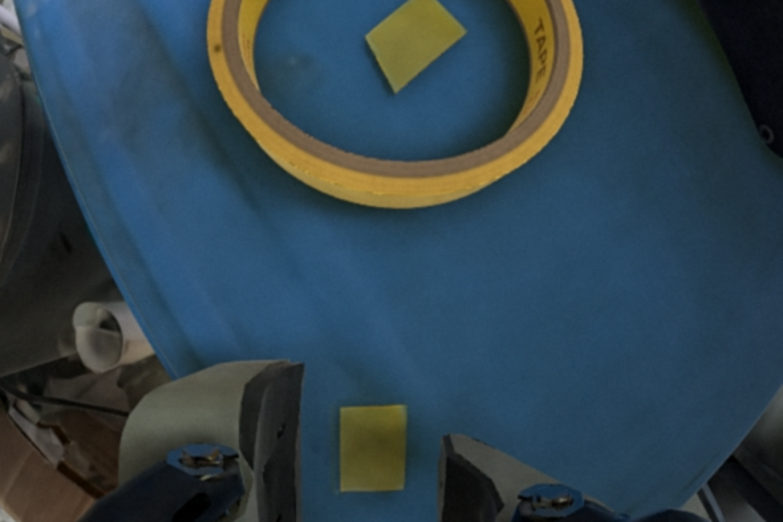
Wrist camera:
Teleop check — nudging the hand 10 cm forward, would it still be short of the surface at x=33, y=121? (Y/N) Y
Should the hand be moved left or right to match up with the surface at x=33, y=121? Left, I think.
